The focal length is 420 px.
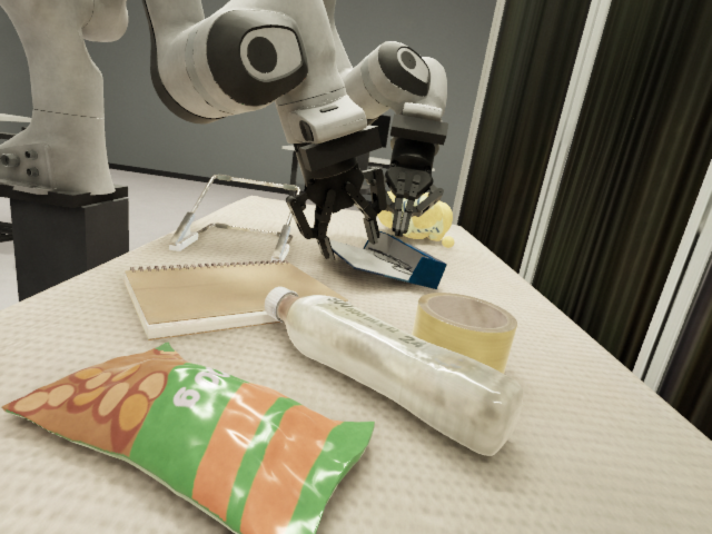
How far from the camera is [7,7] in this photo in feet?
2.129

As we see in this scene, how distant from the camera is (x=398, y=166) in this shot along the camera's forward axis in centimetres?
73.4

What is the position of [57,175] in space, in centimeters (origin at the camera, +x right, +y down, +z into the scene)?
(-53.3, -16.4, 75.5)

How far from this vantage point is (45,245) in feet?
2.601

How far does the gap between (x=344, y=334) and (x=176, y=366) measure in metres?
0.125

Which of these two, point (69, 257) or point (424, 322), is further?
point (69, 257)

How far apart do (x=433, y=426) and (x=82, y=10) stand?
2.825 feet

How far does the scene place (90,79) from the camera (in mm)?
757

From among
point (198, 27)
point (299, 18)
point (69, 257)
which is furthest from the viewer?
point (69, 257)

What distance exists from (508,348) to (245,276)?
0.304 m

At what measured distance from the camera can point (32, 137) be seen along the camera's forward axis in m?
0.751

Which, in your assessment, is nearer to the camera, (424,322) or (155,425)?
(155,425)

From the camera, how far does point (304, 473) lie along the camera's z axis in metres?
0.218

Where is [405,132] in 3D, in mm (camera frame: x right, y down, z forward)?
(81, -219, 691)

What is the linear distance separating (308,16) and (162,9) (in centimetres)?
16.0

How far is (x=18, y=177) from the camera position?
2.529 ft

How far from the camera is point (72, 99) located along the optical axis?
2.440 feet
